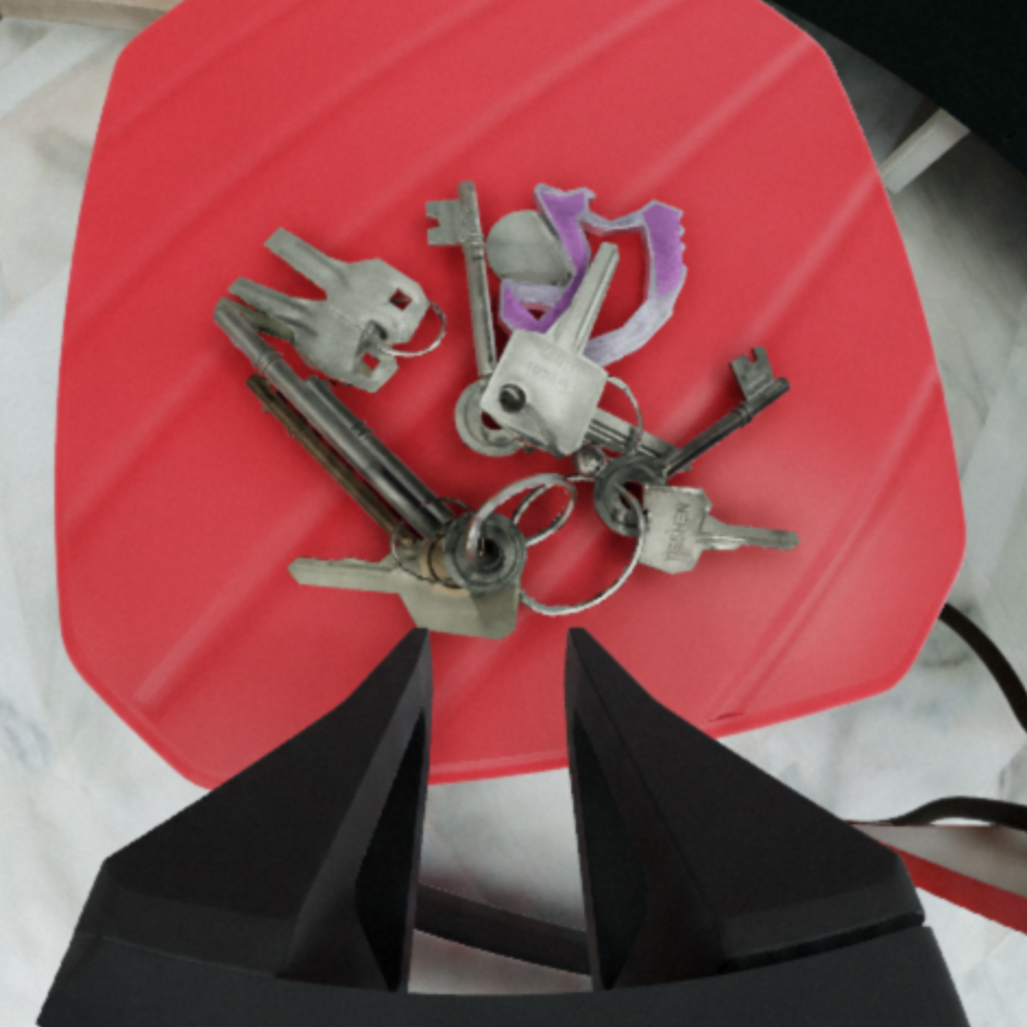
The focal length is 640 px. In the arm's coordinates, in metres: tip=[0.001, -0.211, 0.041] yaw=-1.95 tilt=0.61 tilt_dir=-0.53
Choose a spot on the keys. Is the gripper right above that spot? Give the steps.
Keys: pixel (456, 581)
Where the gripper would land: (483, 635)
Error right in the picture: about -0.006 m
Error up in the picture: about 0.014 m
Picture right, in the arm's axes = (cos(yaw), sin(yaw)) = (cos(-1.95), sin(-1.95)) = (-0.370, -0.929)
Picture up, in the arm's axes = (-sin(yaw), cos(yaw)) = (0.929, -0.370)
Move = error right * picture right + error up * picture up = -0.006 * (-0.370, -0.929) + 0.014 * (0.929, -0.370) = (0.015, 0.000) m
Target = tip + move = (0.001, -0.211) + (0.015, 0.000) = (0.016, -0.211) m
Length of the move = sqrt(0.015^2 + 0.000^2) = 0.015 m
Lined up (within 0.02 m)? 0.015 < 0.02, so yes
